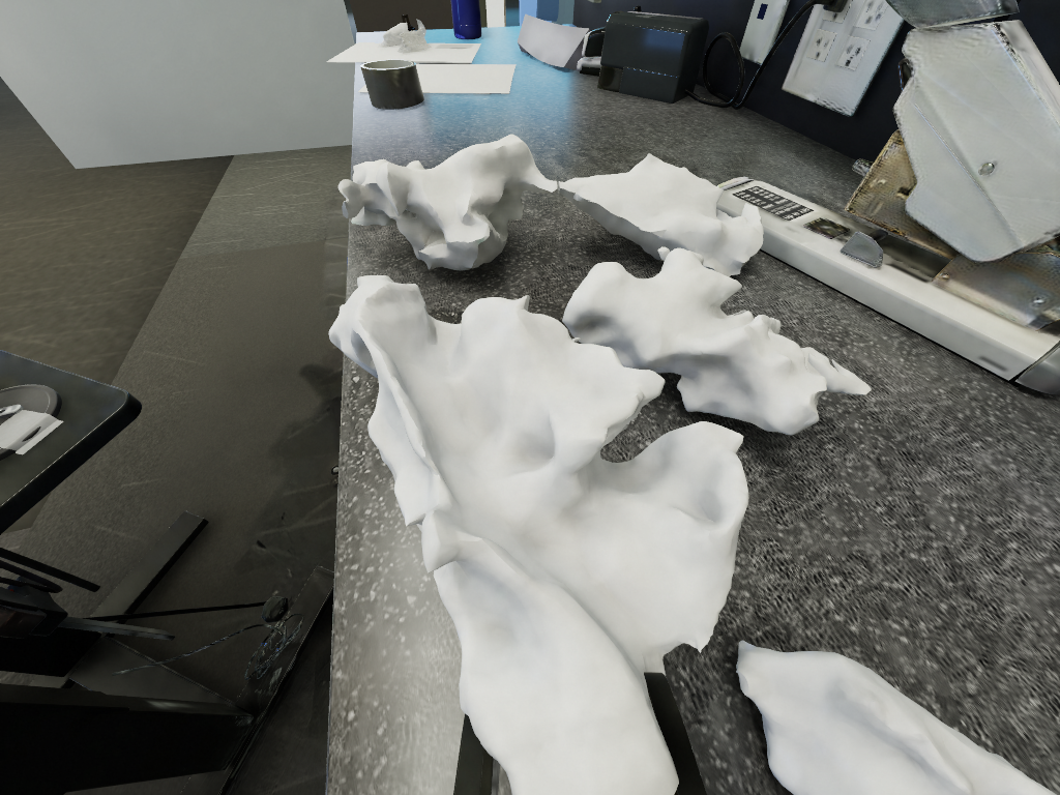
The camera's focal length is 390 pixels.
The object referred to as the dark grey box is roughly 16.9 cm long.
Between the dark grey box and the white crumpled paper @ (x=468, y=432), the greater distance from the camera belongs to the dark grey box.
